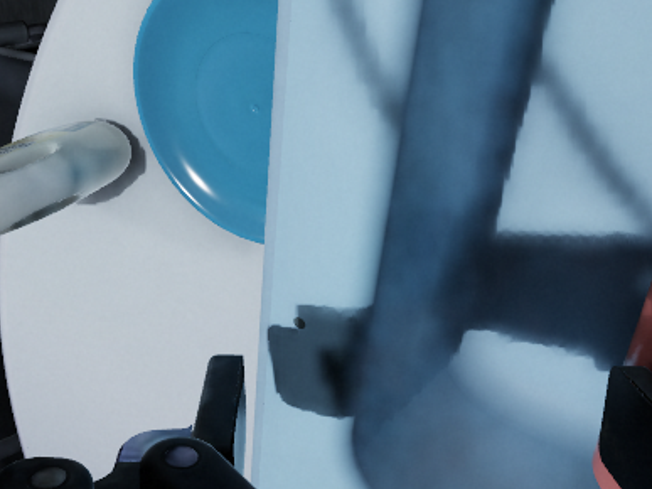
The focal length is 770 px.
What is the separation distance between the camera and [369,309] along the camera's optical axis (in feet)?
0.508

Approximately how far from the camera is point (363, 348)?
16.1 cm

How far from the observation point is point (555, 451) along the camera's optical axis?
0.675 ft

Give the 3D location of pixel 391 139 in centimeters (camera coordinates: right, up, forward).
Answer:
(1.1, 1.8, 13.3)

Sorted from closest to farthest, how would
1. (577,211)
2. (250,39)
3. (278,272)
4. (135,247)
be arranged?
(278,272) < (577,211) < (250,39) < (135,247)

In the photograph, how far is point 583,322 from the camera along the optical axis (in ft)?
0.651

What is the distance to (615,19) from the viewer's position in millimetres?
161

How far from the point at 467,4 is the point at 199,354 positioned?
0.242 metres

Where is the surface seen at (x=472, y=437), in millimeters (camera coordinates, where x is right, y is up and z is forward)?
(38, -51, 206)

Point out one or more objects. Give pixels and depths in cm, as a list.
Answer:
- bottle (9, 198): 26.1 cm

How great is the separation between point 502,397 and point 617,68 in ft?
0.309

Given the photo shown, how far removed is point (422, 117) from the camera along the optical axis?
5.46 inches

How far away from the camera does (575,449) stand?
206mm

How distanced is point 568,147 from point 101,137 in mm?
181

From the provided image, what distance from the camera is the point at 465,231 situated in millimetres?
193

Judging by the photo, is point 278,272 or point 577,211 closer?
point 278,272

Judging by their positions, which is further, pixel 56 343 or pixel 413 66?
pixel 56 343

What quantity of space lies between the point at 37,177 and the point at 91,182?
0.024 meters
